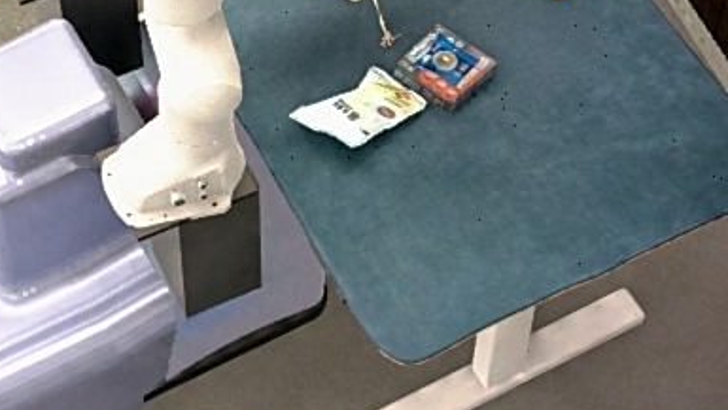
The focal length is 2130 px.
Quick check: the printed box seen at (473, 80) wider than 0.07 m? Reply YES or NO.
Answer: YES
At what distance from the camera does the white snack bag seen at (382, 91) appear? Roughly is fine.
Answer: 3.4 m
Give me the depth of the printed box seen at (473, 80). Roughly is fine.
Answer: 3.4 m
